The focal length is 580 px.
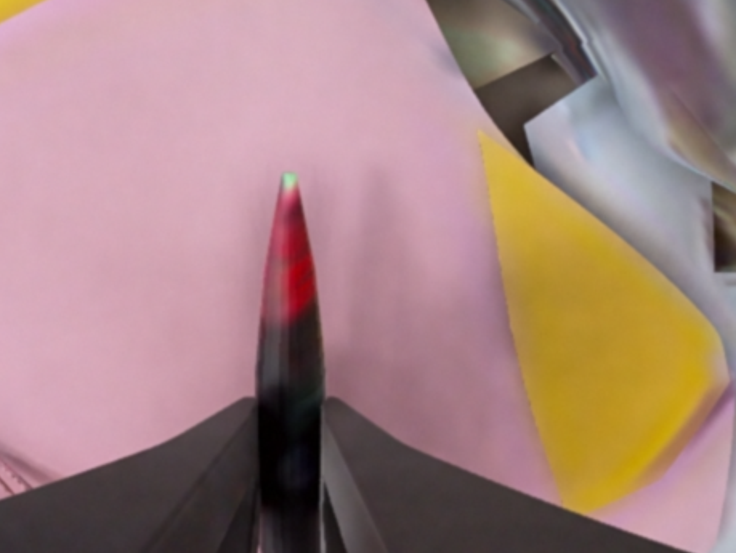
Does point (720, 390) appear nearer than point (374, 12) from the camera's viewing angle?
No

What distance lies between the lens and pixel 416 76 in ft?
0.310

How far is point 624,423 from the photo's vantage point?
0.413ft

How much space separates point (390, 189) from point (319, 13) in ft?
0.108

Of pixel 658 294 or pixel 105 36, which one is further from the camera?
pixel 658 294

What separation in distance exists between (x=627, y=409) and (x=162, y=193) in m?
0.111

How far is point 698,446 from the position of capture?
0.441ft

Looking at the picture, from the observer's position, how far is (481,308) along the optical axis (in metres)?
0.113

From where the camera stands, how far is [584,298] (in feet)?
0.373

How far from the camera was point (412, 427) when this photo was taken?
4.66 inches

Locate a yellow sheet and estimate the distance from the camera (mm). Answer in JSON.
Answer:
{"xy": [619, 335], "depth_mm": 118}

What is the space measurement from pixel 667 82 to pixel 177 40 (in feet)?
0.261

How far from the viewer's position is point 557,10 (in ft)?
0.312

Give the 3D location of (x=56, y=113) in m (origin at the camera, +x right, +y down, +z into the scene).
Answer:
(-0.049, -0.026, 0.080)

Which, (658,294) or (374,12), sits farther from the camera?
(658,294)

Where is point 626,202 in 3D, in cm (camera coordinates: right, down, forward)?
(5.8, -1.6, 12.0)

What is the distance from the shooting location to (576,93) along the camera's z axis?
4.36 inches
